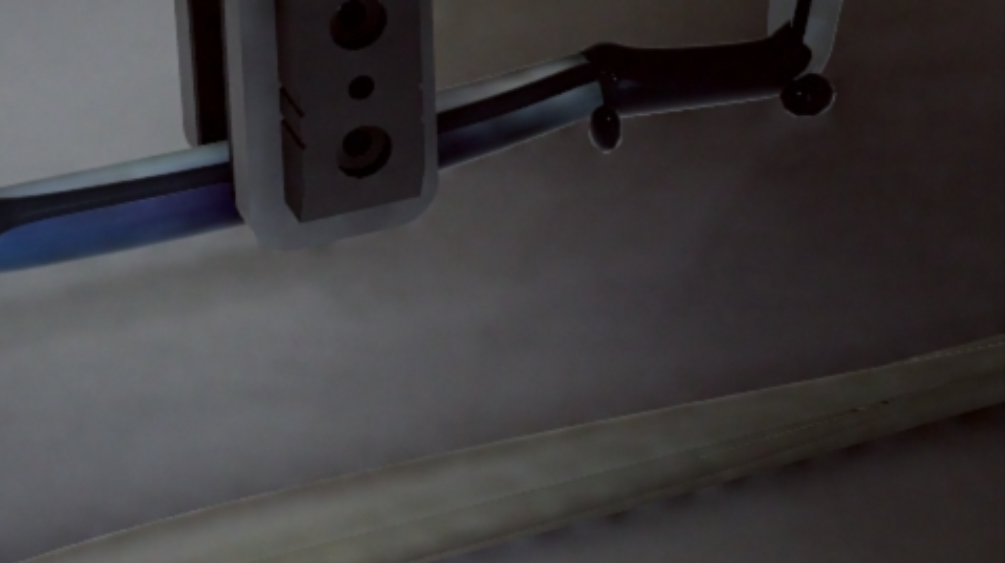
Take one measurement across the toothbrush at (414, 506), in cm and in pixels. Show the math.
True size ≈ 1.1 cm
Edge pixels: (403, 462), (428, 562)
Size in the image = sqrt((428 - 403)^2 + (562 - 462)^2) = 103 px
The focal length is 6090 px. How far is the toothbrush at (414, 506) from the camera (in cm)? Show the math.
Distance = focal length * true size / size in the image = 6090 * 1.1 / 103 = 65.0 cm
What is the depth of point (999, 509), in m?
0.64
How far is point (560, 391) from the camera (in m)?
0.67
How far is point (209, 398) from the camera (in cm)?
67.2
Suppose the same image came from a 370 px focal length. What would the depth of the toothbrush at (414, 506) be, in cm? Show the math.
Distance = focal length * true size / size in the image = 370 * 1.1 / 103 = 4.0 cm
